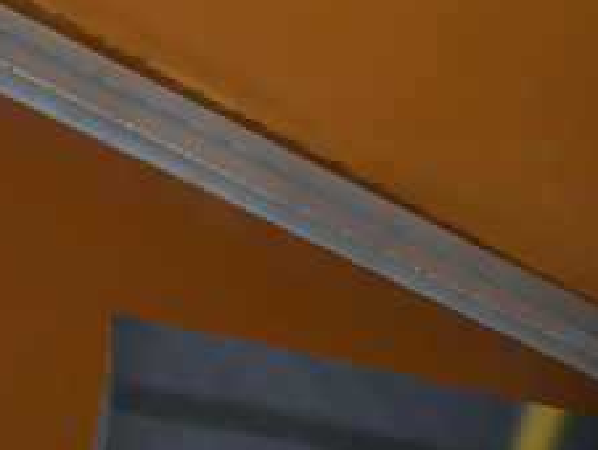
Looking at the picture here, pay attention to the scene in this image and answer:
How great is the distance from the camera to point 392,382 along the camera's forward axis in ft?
0.23

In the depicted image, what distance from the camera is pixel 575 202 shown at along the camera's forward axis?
0.71 m

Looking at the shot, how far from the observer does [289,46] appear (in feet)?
2.09

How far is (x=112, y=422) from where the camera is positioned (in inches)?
2.93

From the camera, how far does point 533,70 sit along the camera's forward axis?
0.61m

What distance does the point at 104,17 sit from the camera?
0.65m

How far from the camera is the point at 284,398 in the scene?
72 millimetres

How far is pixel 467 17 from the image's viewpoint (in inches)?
22.90

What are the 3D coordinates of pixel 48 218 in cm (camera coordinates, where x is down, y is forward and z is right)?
(-0.4, 63.7, -16.2)

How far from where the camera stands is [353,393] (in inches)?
2.80
